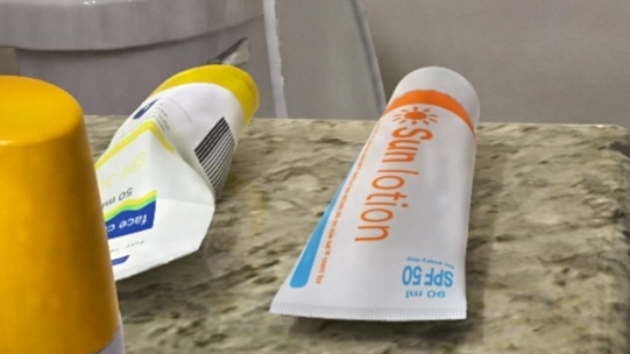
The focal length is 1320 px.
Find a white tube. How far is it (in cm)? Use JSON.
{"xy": [384, 242], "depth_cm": 37.3}
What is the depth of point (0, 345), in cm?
15.9
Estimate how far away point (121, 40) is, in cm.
107.4
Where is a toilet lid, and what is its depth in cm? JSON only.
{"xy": [333, 35], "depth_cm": 134.8}
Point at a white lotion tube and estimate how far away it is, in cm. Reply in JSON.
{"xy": [155, 200], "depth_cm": 40.8}
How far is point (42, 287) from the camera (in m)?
0.16
